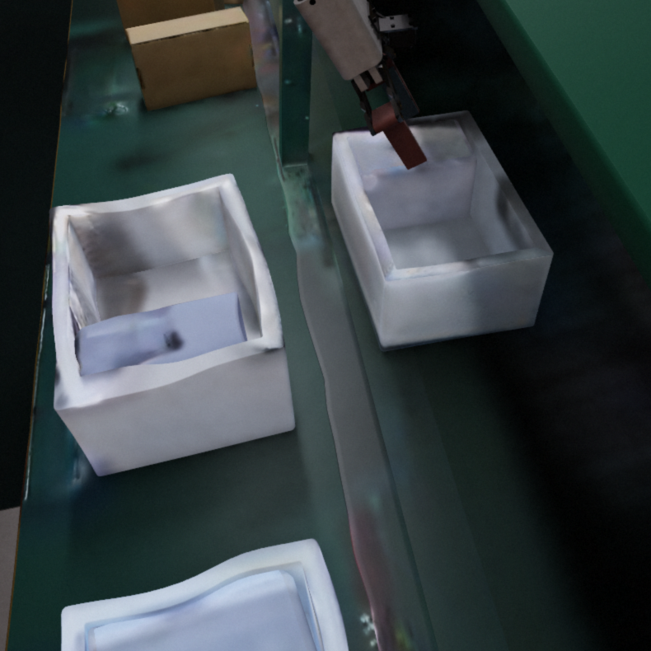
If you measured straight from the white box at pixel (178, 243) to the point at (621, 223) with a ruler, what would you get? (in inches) 25.9 inches
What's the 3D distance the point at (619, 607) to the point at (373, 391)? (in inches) 11.9 inches
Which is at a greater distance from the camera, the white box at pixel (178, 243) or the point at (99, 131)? the point at (99, 131)
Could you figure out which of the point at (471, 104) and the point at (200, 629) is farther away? the point at (471, 104)
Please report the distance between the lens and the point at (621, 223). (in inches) 10.1 inches
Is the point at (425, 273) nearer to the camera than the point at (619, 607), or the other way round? the point at (619, 607)
